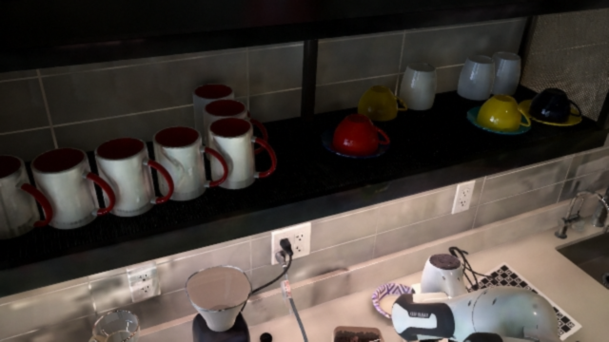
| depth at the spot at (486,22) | 5 feet. |
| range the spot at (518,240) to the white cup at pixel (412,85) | 3 feet. |
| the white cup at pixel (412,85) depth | 4 feet. |
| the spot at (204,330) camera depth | 4 feet. |
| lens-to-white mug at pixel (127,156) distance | 3 feet. |
